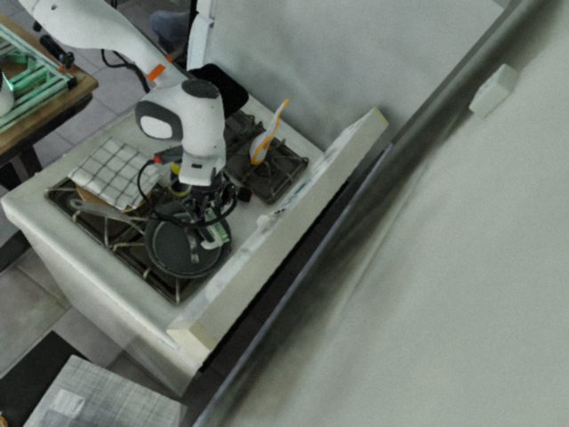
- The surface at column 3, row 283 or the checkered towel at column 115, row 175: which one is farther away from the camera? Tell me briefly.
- The surface at column 3, row 283 is the more distant one.
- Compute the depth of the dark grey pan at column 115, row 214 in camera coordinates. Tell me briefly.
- The camera is 87.9 cm from the dark grey pan at column 115, row 214.
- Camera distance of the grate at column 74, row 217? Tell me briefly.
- Roughly 92.7 cm.
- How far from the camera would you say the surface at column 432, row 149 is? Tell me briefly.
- I'd say 116.8 cm.
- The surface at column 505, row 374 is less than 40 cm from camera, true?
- Yes.
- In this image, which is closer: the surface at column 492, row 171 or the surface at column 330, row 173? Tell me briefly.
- Looks like the surface at column 492, row 171.
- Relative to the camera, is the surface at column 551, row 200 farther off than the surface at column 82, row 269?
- No.
